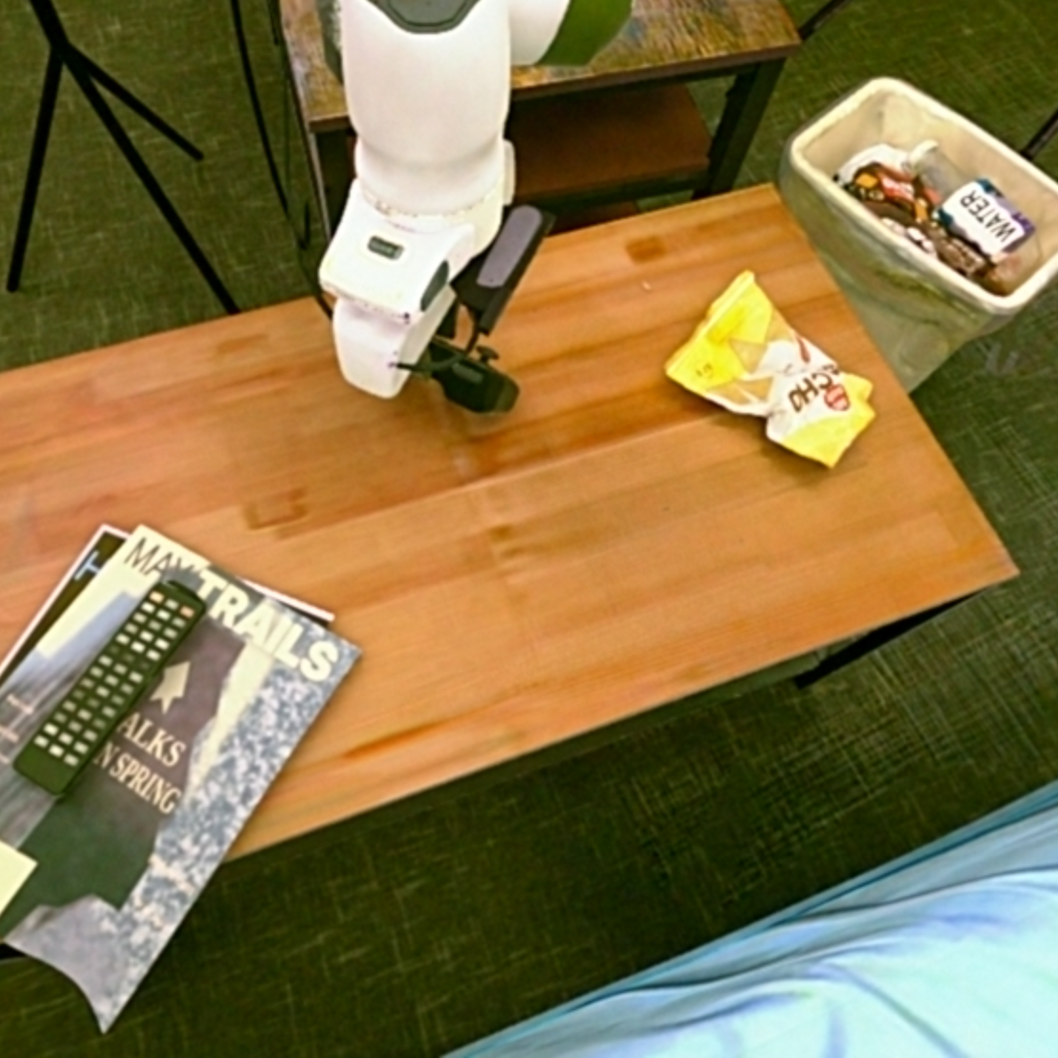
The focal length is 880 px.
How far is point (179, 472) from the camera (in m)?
0.745
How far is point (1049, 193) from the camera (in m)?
1.052
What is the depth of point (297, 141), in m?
1.543
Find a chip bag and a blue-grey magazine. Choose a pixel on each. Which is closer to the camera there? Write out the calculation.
Chip bag: pixel (834, 406), depth ≈ 76.8 cm
Blue-grey magazine: pixel (120, 908), depth ≈ 59.0 cm
Compare the depths: 59.0 < 76.8
Closer to the camera: blue-grey magazine
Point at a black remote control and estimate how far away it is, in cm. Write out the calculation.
Pixel: (172, 623)
Edge pixels: (87, 666), (136, 705)
Apparent size = √((136 − 87)² + (705 − 666)²) = 63 px
True size ≈ 4.6 cm
Depth = focal length × true size / apparent size = 880 × 4.6 / 63 = 64.3 cm
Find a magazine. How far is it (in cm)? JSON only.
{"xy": [37, 632], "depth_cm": 67.4}
